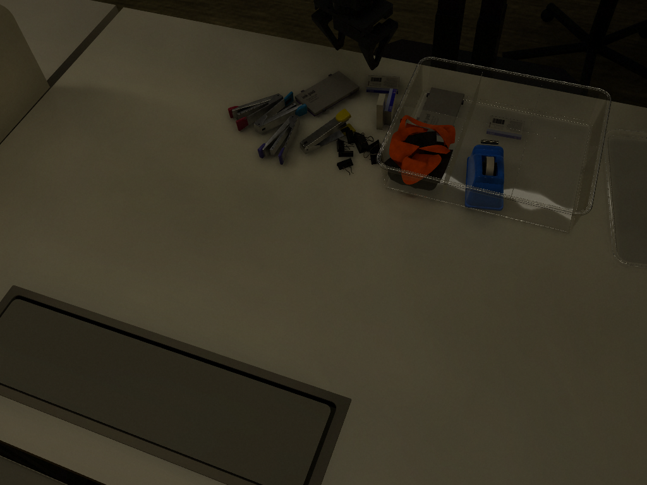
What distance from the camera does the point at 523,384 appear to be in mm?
739

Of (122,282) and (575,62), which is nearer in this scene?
(122,282)

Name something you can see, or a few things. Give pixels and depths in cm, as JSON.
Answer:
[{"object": "purple tipped stapler", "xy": [279, 136], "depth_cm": 97.8}, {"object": "yellow tipped stapler", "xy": [326, 135], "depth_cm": 96.8}]

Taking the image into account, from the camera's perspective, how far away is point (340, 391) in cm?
74.9

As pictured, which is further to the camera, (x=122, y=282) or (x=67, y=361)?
(x=122, y=282)

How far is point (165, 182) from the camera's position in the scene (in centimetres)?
96.1

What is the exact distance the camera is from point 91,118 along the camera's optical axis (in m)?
1.054

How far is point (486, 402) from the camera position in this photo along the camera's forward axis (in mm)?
730

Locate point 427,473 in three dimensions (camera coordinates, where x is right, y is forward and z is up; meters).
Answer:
(0.116, 0.688, -0.257)

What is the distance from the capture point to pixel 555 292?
80.8 cm

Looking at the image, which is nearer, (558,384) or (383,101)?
(558,384)

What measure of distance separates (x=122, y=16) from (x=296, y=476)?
953mm

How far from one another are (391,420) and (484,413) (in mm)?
109

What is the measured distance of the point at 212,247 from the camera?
884mm

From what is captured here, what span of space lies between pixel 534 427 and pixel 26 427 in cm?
60.2

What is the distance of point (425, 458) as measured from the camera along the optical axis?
698mm

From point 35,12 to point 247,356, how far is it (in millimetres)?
899

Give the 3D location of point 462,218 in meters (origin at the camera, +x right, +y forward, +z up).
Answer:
(0.199, 0.885, 0.035)
